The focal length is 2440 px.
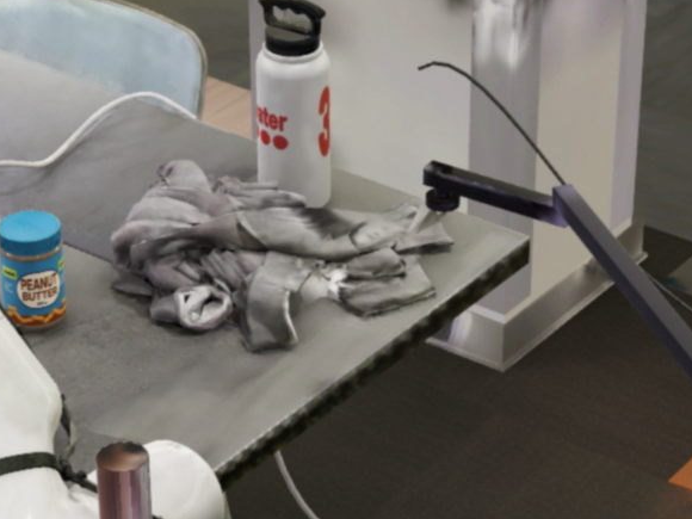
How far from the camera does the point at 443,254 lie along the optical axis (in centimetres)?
298.5

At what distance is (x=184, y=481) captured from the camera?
1.97 metres

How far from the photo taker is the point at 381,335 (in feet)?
9.27

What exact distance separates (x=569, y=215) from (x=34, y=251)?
678mm

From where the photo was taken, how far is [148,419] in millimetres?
2677

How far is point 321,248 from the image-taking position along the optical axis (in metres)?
2.88

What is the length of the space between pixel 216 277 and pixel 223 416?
0.738ft

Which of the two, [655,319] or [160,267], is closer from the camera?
[655,319]

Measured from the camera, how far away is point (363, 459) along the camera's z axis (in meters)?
4.27

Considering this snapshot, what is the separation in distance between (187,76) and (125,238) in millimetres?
818

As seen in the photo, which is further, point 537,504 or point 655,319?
point 537,504

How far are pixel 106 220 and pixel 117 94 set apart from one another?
34.8cm

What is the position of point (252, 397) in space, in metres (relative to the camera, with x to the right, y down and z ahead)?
(-0.104, 0.154, 2.714)

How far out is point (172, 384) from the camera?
2.74m

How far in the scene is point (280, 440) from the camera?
8.821 feet

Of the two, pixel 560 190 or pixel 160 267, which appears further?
pixel 160 267

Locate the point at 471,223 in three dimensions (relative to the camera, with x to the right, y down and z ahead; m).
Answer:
(0.157, -0.045, 3.051)
